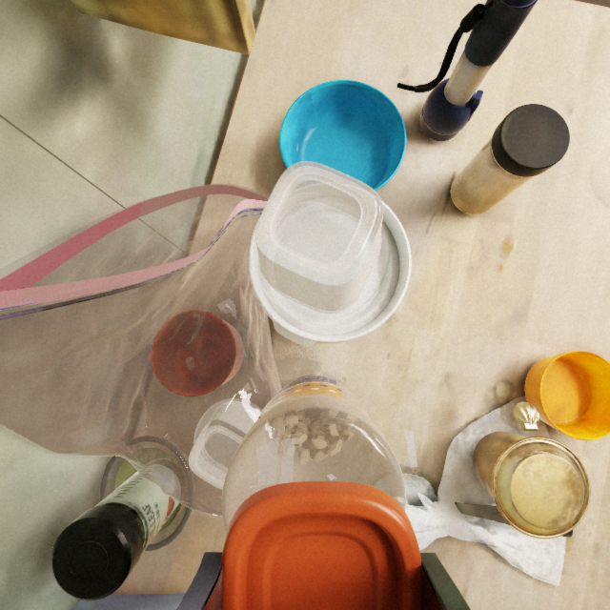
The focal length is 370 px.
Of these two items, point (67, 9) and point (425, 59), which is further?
point (425, 59)

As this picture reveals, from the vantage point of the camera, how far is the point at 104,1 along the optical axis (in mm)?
176

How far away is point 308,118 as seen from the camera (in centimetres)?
36.6

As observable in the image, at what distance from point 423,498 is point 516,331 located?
0.179 meters

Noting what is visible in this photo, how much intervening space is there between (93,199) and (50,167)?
3.9 centimetres

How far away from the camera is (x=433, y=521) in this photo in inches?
12.40

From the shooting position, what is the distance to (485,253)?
36.2 cm

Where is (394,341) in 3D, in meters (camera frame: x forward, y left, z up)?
(0.356, -0.087, -0.036)

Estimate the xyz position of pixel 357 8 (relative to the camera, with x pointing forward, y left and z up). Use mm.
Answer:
(394, -57, 320)

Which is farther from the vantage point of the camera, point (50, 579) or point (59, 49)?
point (50, 579)

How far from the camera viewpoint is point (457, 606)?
9.7 cm

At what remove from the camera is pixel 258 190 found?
0.376 metres

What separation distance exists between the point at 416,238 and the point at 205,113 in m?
0.243

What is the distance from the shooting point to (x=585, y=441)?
341 mm

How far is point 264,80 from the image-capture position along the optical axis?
388 mm

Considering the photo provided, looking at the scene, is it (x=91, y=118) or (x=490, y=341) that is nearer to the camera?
(x=91, y=118)

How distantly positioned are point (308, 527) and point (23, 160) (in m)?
0.207

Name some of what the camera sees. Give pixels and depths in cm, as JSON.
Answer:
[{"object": "translucent plastic container", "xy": [342, 243], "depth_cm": 15.1}, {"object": "gold metallic cup", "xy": [541, 498], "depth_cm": 27.0}, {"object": "dark-capped container", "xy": [86, 575], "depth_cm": 22.4}, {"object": "spice jar", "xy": [472, 181], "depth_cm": 32.0}]
